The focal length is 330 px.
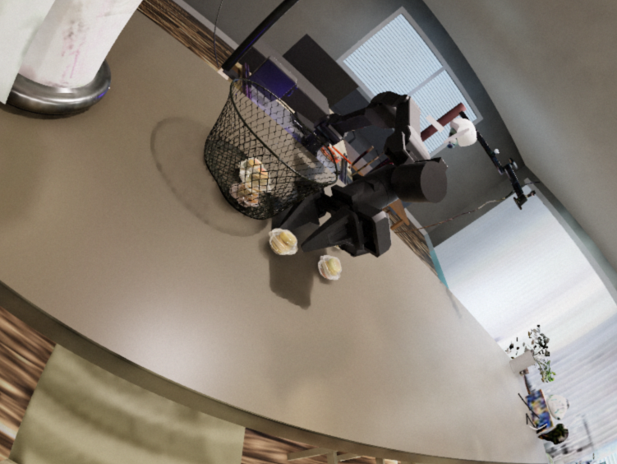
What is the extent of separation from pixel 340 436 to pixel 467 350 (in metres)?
0.75

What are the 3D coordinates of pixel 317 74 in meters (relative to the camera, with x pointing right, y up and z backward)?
(0.044, 0.756, -1.468)

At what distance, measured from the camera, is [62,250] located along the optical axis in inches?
8.49

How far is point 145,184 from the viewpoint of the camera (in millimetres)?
330

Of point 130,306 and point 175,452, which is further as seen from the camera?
point 175,452

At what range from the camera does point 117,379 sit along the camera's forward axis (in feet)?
1.42

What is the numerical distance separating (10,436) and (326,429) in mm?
969

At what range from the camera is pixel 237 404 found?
261mm

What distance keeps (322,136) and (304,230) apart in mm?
525

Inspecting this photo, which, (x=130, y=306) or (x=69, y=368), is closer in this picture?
(x=130, y=306)

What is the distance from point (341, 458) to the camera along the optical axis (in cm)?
140.8

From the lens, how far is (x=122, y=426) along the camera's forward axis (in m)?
0.39

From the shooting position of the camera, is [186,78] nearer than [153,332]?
No

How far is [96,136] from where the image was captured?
1.001 ft

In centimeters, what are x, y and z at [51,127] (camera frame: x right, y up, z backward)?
(-26.6, 11.1, -25.9)

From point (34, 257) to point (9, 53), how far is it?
182 mm

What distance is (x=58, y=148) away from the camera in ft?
0.84
